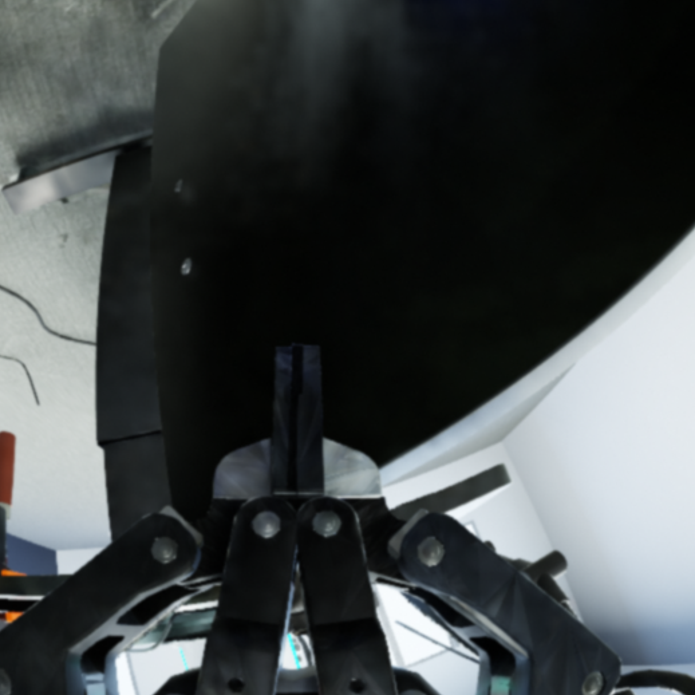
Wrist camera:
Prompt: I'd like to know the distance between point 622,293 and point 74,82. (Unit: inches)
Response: About 35.2 in.

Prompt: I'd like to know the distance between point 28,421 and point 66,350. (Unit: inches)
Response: About 23.2 in.

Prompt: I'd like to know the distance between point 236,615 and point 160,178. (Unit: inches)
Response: About 11.3 in.

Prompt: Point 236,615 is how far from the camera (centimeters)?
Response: Approximately 5.9 cm.

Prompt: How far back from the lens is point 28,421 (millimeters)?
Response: About 1381 mm.

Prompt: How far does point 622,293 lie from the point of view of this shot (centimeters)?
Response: I'd say 7.1 cm.

